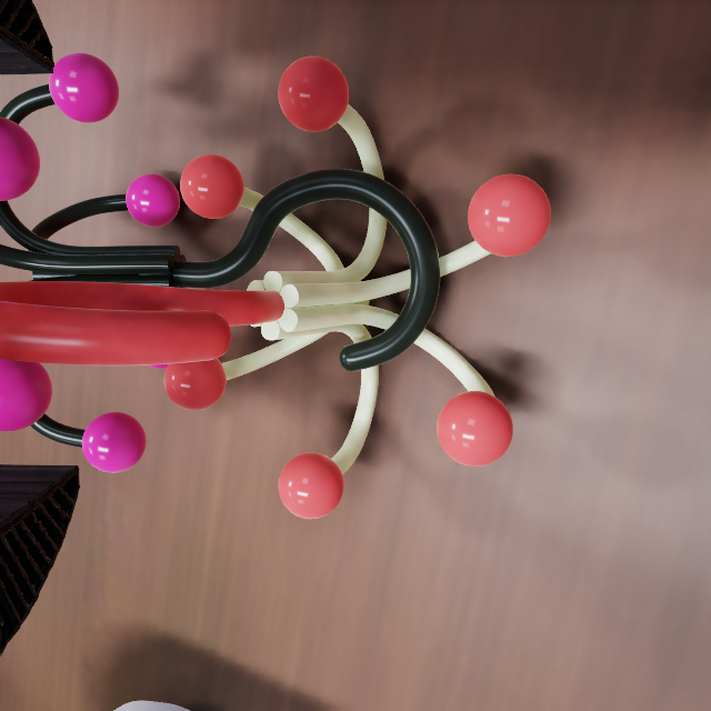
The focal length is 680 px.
**Tell me which of the surface at x=652, y=42 and the black hook at pixel x=154, y=204 sits nearer to the lens.**
the surface at x=652, y=42

**Which is nearer in depth, the surface at x=579, y=608 or the surface at x=217, y=33?**
the surface at x=579, y=608

**what is distance between the black hook at pixel x=154, y=204 and the surface at x=579, y=608**
7.7 inches

